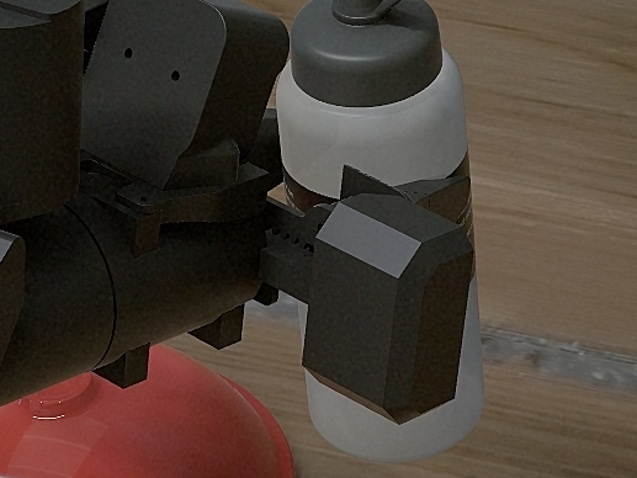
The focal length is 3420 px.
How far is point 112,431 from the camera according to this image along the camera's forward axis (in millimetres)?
1225

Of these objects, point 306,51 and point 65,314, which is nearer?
point 65,314

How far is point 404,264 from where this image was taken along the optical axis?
1.003m

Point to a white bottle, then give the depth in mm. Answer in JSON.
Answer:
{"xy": [345, 81], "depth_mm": 1074}

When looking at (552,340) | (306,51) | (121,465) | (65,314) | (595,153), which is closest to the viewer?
(65,314)

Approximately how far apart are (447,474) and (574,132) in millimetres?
219

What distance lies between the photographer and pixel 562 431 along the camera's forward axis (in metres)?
1.280

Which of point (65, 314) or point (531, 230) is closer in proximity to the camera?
point (65, 314)

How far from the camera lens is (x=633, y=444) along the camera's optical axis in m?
1.271

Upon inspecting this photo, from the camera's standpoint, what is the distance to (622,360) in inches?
51.58

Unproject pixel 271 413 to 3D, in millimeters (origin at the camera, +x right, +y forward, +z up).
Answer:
(-18, 1302, -66)

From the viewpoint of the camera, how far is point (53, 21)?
94.6 centimetres

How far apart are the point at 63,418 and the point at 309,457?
4.09 inches

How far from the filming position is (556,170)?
141.0 centimetres

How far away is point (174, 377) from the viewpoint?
4.120ft

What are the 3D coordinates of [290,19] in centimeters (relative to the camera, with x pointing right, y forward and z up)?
(-1.3, 151.6, 9.7)

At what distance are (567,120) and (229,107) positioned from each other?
441mm

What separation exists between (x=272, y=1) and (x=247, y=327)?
0.231 meters
